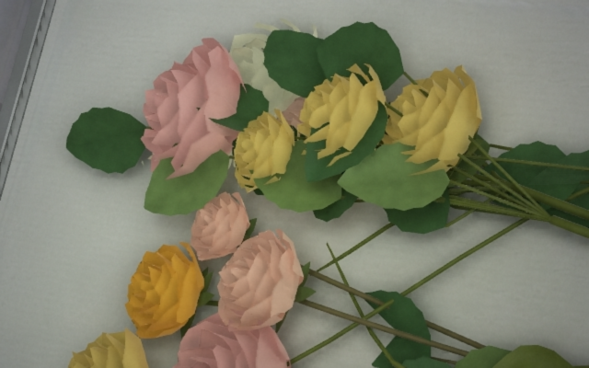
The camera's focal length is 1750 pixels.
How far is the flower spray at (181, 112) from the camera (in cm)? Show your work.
Actual size ≈ 6.4 cm
Opposite edges: (144, 131), (242, 83)
Apparent size = sqrt((242 - 144)^2 + (131 - 83)^2) = 109 px
Depth = focal length * actual size / apparent size = 1750 * 6.4 / 109 = 102.8 cm
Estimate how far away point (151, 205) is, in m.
1.005
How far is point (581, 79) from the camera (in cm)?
96.0
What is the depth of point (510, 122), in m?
0.969
